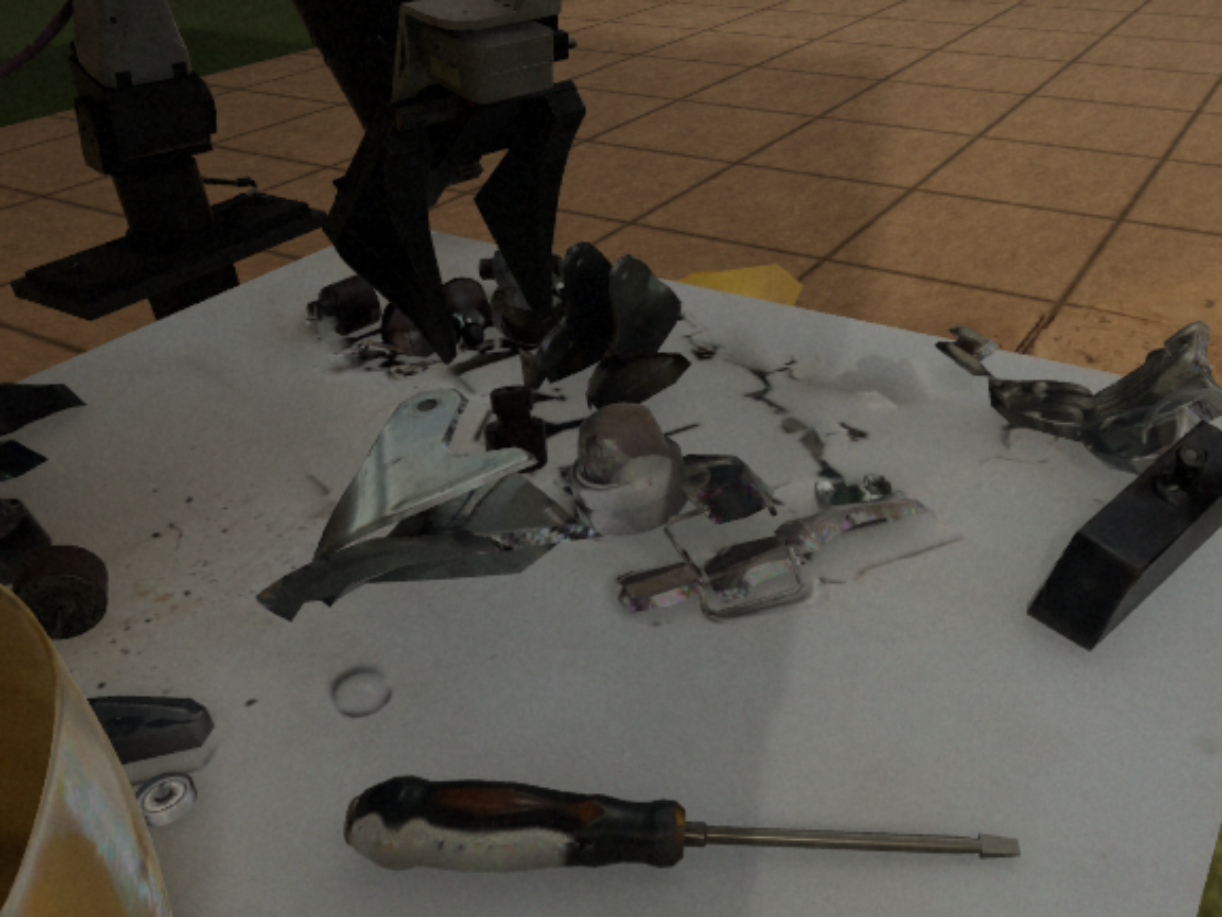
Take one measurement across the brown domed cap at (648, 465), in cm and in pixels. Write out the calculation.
True size ~ 8.5 cm
Opposite edges: (568, 476), (731, 455)
Size in pixels = sqrt((731 - 568)**2 + (476 - 455)**2) = 164 px
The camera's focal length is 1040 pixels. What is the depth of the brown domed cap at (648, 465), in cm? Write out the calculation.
Distance from the camera = focal length * true size / size in pixels = 1040 * 8.5 / 164 = 53.9 cm
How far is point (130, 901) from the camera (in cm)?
26.9
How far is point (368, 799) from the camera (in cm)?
35.8
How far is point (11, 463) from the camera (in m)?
0.556
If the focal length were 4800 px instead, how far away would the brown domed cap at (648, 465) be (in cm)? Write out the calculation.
Distance from the camera = focal length * true size / size in pixels = 4800 * 8.5 / 164 = 248.8 cm
